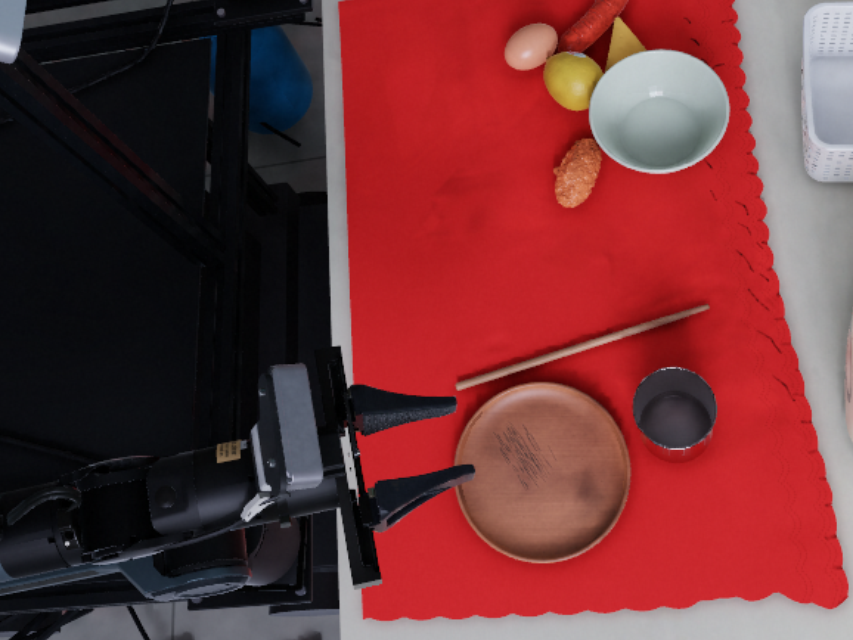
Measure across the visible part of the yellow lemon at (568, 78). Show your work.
Actual span ~ 5.3 cm
Opposite edges: (558, 102), (580, 53)
Apparent span = sqrt((580 - 558)**2 + (102 - 53)**2) = 54 px
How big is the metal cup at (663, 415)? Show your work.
Actual span ~ 6.6 cm
Opposite edges: (633, 415), (716, 415)
Apparent span = 716 - 633 = 83 px
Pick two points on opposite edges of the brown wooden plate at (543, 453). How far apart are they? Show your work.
Actual span ~ 15.3 cm
Opposite edges: (542, 381), (542, 563)
Apparent span = 563 - 381 = 182 px
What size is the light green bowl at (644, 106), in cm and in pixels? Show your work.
Actual span ~ 12.8 cm
Opposite edges: (589, 111), (728, 111)
Apparent span = 728 - 589 = 139 px
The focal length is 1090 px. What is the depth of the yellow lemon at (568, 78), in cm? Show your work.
Depth = focal length * actual span / apparent span = 1090 * 5.3 / 54 = 107.0 cm
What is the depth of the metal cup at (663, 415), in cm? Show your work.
Depth = focal length * actual span / apparent span = 1090 * 6.6 / 83 = 86.7 cm
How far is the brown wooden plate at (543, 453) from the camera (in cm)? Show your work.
Depth = focal length * actual span / apparent span = 1090 * 15.3 / 182 = 91.6 cm
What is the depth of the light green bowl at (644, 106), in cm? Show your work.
Depth = focal length * actual span / apparent span = 1090 * 12.8 / 139 = 100.4 cm
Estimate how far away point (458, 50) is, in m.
1.143
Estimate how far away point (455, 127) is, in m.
1.106
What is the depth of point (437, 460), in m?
0.973
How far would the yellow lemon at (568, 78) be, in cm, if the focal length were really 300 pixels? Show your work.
Depth = focal length * actual span / apparent span = 300 * 5.3 / 54 = 29.4 cm
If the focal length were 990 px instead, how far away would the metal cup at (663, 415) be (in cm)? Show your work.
Depth = focal length * actual span / apparent span = 990 * 6.6 / 83 = 78.7 cm
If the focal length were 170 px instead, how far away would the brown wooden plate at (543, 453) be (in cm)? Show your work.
Depth = focal length * actual span / apparent span = 170 * 15.3 / 182 = 14.3 cm
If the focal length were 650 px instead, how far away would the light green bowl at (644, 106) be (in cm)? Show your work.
Depth = focal length * actual span / apparent span = 650 * 12.8 / 139 = 59.9 cm
